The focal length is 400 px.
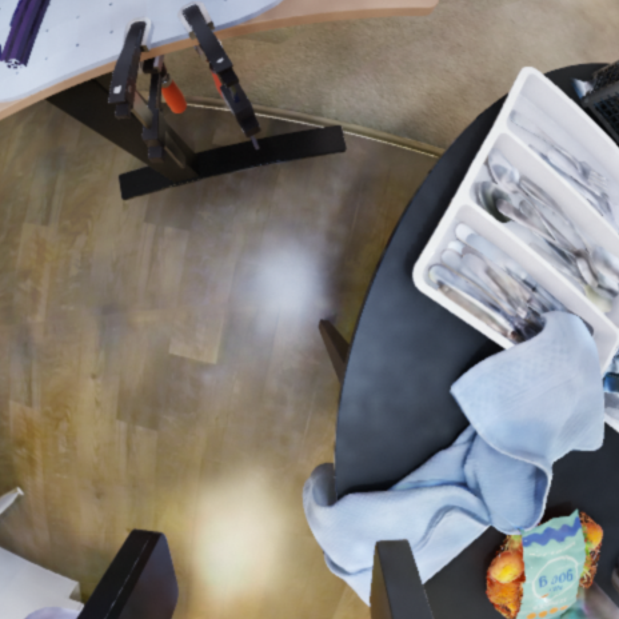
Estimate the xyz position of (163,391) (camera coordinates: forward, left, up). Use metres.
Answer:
(1.153, 0.446, -0.251)

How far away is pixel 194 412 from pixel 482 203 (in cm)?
104.0

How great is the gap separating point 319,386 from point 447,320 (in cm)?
79.7

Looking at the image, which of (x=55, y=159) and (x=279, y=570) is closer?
(x=55, y=159)

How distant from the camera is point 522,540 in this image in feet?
1.372

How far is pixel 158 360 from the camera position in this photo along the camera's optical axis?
3.741 ft

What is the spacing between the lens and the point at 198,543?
1.226 meters

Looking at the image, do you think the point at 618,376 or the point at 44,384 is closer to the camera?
the point at 618,376

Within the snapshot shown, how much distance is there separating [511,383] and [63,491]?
4.942 ft

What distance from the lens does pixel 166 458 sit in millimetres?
1180

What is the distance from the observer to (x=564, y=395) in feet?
1.172

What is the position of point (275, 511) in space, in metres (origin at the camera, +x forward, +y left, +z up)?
(1.219, 0.114, -0.675)

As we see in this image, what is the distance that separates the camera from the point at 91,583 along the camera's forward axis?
1.243 metres

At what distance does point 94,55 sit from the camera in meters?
0.306

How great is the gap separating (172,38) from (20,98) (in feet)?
0.606

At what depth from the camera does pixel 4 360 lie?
1116 mm

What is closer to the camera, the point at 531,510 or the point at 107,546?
the point at 531,510
